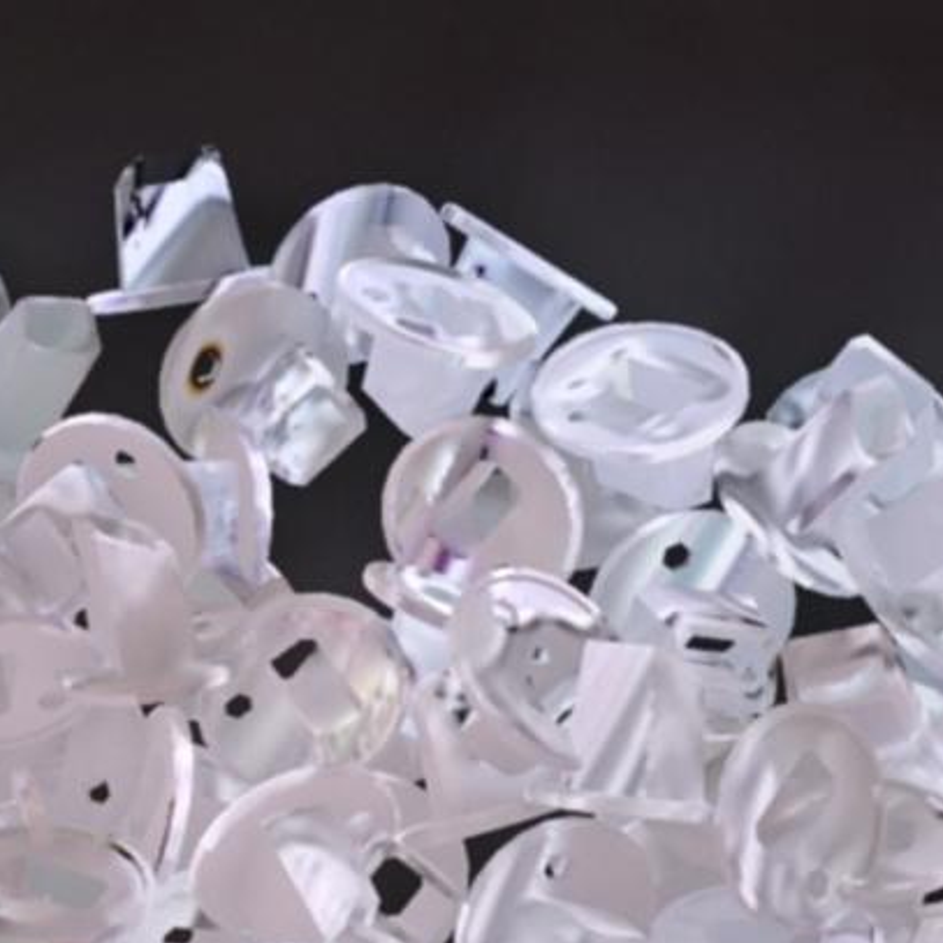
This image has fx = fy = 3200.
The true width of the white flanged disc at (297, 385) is 33 millimetres.
